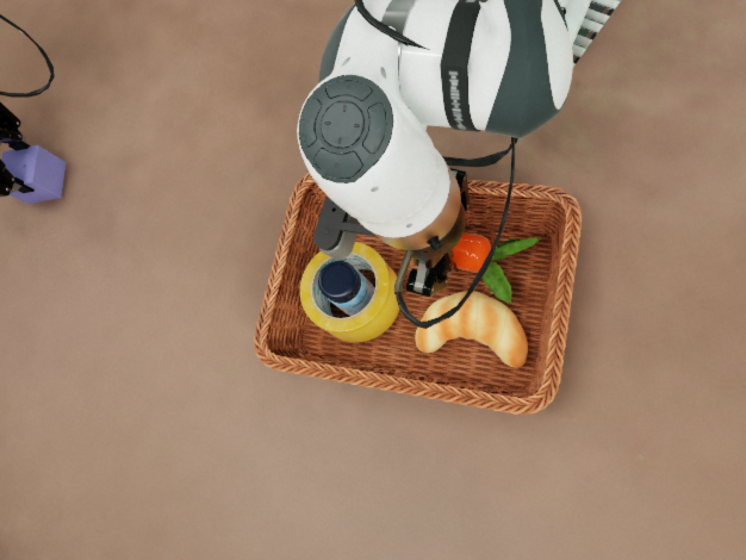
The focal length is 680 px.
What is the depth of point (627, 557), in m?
0.67
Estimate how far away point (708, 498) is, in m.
0.67
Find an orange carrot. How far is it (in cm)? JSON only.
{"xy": [495, 284], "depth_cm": 74.7}
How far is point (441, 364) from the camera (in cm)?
77.6
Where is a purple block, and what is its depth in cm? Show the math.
Pixel: (45, 179)
Opposite edges: (30, 146), (41, 201)
Apparent size = sqrt((41 - 30)^2 + (201 - 146)^2) = 56 px
Actual size ≈ 8.3 cm
Depth = focal length * actual size / apparent size = 680 * 8.3 / 56 = 100.8 cm
